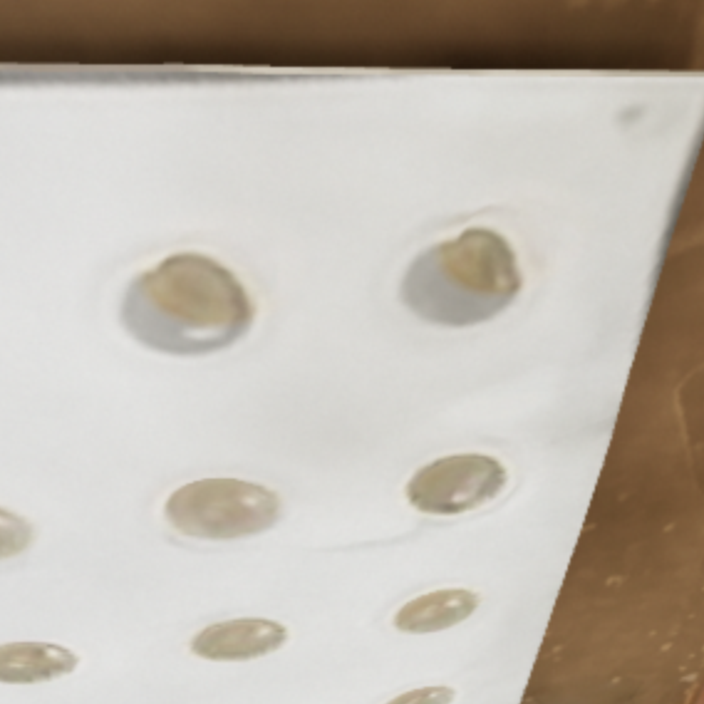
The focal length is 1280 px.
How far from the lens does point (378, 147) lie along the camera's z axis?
14.0cm

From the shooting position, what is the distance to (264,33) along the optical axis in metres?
0.15

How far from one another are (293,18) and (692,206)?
69 millimetres

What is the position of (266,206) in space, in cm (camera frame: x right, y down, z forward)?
(-0.9, -1.6, 14.4)

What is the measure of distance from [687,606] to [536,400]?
0.449 feet

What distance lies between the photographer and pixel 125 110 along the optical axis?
0.435ft

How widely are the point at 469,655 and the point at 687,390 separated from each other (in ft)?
0.21

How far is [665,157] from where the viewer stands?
0.15m

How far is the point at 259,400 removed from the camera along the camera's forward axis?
16.9cm

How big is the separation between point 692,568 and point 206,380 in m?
0.15

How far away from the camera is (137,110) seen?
133 millimetres

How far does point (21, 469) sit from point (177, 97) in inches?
2.52

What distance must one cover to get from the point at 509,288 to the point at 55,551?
0.08 meters

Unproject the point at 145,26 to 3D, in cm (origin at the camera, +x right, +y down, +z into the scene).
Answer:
(-2.3, -3.7, 14.9)

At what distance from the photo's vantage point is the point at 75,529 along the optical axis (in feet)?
0.61

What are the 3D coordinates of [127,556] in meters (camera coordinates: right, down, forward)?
(-0.033, 0.030, 0.193)

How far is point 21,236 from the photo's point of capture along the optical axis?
14.3 centimetres

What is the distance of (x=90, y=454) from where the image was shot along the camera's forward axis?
173mm
